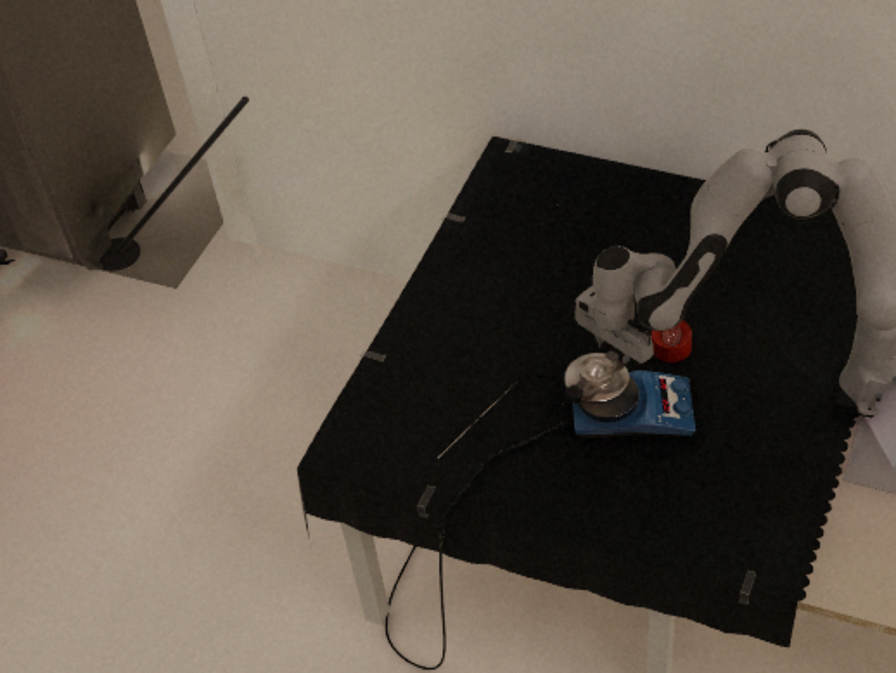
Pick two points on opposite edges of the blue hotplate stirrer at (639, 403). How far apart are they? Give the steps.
Physical span ≈ 28.8 cm
Endpoints: (564, 405), (691, 402)
Span in pixels = √((691 − 564)² + (405 − 402)²) = 127 px
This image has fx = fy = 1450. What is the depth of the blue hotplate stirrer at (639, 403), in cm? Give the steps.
Distance = focal length × physical span / span in pixels = 1450 × 28.8 / 127 = 328.8 cm
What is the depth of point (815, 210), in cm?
280.1
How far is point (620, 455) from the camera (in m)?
3.22
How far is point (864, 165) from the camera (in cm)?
283.1
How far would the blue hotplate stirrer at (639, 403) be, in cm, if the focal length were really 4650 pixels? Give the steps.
Distance = focal length × physical span / span in pixels = 4650 × 28.8 / 127 = 1054.5 cm
